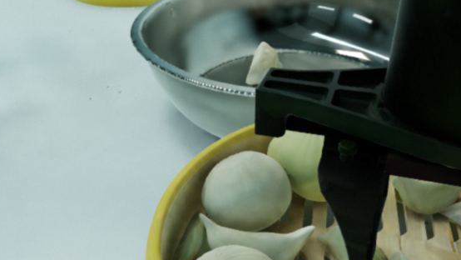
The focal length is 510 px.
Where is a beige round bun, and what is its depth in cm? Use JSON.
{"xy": [256, 186], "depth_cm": 26.6}
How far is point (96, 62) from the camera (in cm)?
55.0
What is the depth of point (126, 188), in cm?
37.3
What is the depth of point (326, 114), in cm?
17.0
